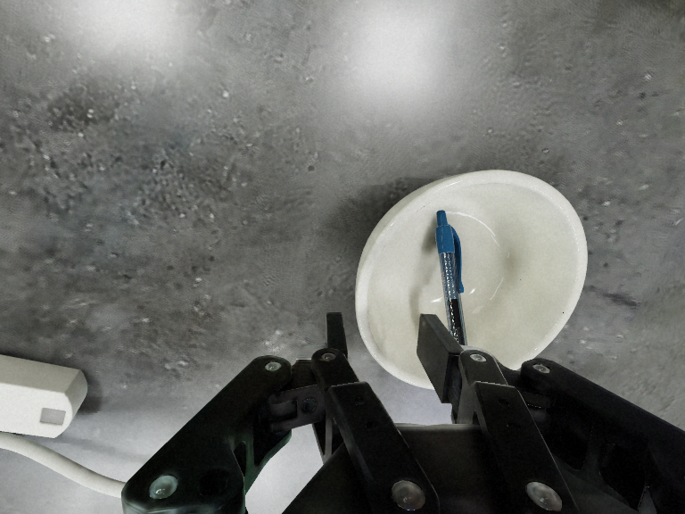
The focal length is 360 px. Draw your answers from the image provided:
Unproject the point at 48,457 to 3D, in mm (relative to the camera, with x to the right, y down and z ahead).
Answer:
(-201, 136, 231)

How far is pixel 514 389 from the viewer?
0.10 m

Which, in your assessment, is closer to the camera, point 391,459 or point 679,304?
point 391,459

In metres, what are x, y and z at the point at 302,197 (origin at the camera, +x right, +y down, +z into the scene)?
(-0.026, -0.038, 0.225)

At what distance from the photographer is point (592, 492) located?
7.8 centimetres

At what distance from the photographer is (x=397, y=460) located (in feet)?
0.24

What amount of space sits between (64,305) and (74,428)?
10.4 cm

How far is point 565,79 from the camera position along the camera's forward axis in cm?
23.0

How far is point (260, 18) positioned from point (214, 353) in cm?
21.3

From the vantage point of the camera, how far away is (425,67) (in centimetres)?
21.1

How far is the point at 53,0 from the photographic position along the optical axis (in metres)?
0.17

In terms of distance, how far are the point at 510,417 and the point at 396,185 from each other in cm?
16.8

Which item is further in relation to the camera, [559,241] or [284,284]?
[284,284]

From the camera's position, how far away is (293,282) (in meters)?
0.24

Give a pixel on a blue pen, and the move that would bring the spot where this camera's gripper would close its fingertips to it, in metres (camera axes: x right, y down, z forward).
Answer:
(447, 231), offset (0.048, -0.051, 0.058)

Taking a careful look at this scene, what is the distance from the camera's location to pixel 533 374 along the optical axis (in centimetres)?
11.7

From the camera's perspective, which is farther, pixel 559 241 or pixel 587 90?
pixel 587 90

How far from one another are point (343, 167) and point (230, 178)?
0.07 metres
